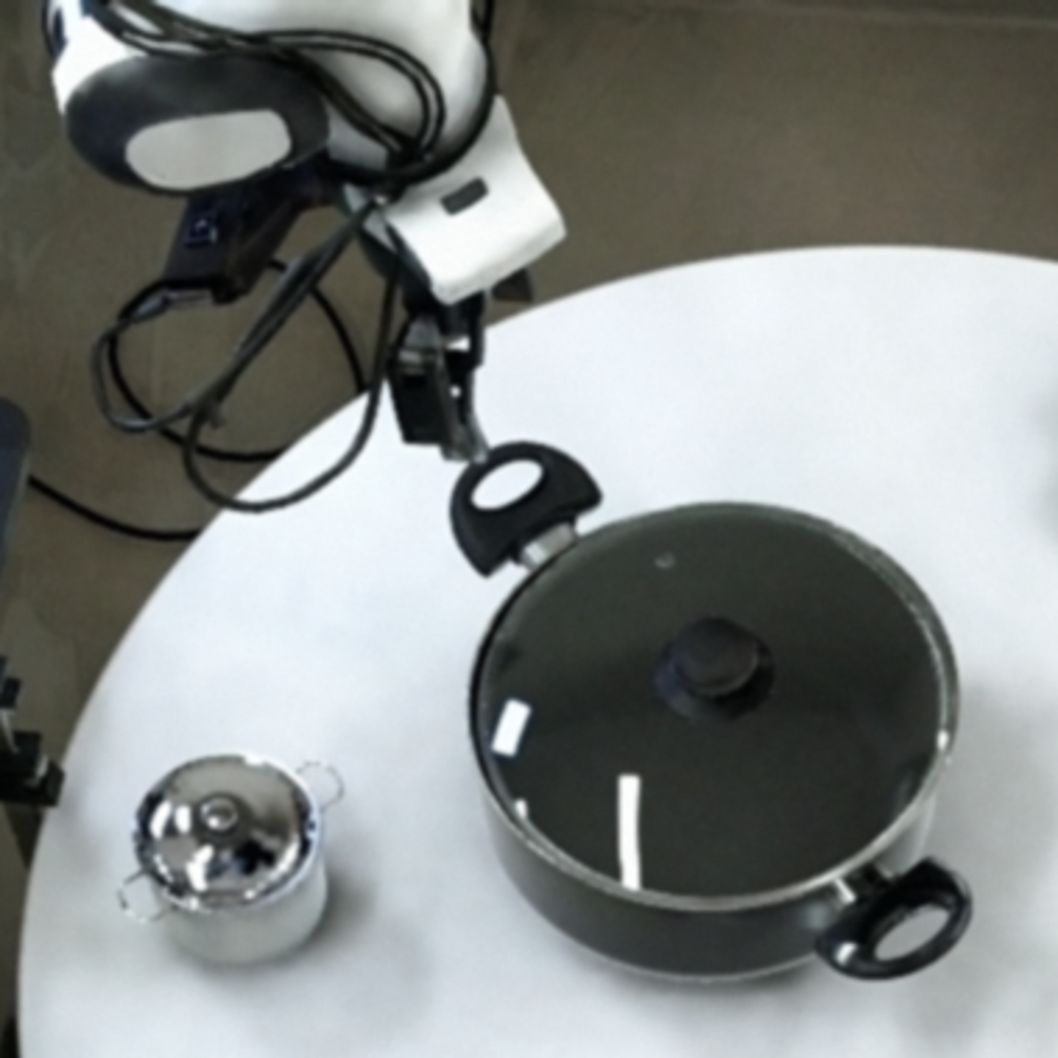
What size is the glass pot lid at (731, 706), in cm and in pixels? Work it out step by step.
Real size ≈ 24.8 cm
Opposite edges: (478, 706), (959, 706)
Size in pixels = 959 − 478 = 481 px
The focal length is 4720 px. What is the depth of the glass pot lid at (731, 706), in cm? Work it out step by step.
Distance = focal length × real size / size in pixels = 4720 × 24.8 / 481 = 243.4 cm
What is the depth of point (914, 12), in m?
3.75
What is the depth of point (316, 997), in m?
2.47
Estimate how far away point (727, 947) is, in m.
2.42
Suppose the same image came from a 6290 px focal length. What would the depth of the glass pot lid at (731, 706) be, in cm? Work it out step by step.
Distance = focal length × real size / size in pixels = 6290 × 24.8 / 481 = 324.3 cm
